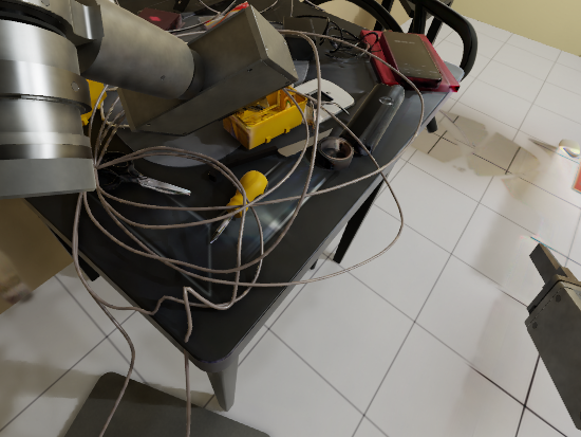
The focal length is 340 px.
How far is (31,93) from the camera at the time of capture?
0.138 metres

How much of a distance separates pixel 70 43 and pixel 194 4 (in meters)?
0.642

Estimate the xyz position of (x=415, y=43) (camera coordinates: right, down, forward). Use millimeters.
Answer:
(233, -327, 644)

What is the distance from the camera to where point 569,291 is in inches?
9.34

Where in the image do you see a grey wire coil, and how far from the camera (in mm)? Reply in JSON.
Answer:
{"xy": [154, 255], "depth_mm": 310}

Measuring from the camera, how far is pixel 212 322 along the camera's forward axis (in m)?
0.311

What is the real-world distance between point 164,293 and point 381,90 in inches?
17.47

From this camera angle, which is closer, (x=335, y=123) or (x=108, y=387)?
(x=335, y=123)

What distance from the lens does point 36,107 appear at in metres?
0.144

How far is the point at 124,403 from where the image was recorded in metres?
0.839

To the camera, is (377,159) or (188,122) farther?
(377,159)

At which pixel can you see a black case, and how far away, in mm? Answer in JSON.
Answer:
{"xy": [373, 127], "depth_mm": 478}

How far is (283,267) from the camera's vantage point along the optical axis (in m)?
0.355

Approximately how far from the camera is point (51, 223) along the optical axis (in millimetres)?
352

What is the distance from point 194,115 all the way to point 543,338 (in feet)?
1.111

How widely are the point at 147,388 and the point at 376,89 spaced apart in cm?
88.7

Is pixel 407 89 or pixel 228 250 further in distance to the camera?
pixel 407 89

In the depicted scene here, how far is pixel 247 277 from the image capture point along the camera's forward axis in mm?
342

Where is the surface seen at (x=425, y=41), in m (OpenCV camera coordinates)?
(0.268, -0.353, 0.689)
